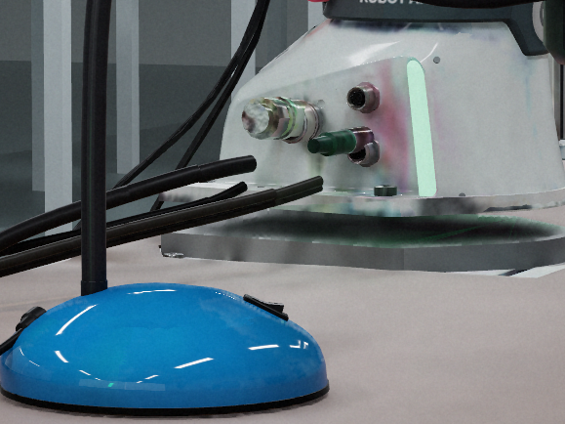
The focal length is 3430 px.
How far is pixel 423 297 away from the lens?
178.0cm

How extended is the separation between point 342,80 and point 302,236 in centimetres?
9.3

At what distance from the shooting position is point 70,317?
1442 mm

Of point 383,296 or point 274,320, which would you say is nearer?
point 274,320

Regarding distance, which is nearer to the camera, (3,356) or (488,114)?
(3,356)

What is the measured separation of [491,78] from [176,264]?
0.204 meters

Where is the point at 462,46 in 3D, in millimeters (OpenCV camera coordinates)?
(100, -92, 1909)

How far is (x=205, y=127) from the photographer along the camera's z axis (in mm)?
2087

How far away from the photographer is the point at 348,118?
192.8 cm

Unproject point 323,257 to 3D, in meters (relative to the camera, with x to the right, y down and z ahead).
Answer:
(0.023, 0.025, 1.917)

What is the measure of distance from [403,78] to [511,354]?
1.160 feet

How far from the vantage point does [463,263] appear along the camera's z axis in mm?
1905

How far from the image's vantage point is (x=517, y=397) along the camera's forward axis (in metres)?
1.461

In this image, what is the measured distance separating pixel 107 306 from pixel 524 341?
26.3 cm

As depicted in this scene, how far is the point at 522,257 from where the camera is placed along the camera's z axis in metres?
1.919

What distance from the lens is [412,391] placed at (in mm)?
1476

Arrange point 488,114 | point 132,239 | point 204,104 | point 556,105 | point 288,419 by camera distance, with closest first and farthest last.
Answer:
point 288,419
point 132,239
point 488,114
point 204,104
point 556,105
